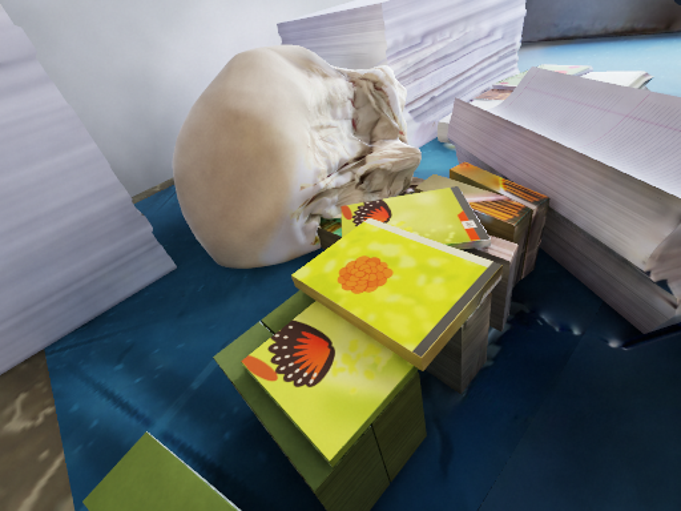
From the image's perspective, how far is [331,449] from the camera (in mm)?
318

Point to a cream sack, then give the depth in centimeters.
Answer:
(261, 161), 74.2 centimeters

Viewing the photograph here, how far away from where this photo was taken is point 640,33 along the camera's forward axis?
1777 millimetres

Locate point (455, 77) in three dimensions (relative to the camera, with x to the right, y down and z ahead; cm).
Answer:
(41.7, -64.3, 122.8)

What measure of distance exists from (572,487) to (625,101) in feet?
2.15

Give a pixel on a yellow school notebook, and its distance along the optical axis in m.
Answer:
(379, 258), 0.479 m

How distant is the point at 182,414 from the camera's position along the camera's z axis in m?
0.59

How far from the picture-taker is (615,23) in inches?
71.75

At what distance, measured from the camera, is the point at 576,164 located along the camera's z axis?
54.1 centimetres

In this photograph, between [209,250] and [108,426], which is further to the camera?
[209,250]

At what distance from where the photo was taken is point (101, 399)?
2.125 feet

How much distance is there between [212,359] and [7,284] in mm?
476

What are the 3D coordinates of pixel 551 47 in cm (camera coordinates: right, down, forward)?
(120.8, -119.3, 194.4)

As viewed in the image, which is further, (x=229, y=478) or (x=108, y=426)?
(x=108, y=426)

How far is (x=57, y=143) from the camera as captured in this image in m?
0.70

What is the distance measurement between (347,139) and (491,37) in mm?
853

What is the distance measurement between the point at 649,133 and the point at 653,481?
0.53 metres

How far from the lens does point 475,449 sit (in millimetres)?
452

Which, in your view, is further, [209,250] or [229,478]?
[209,250]
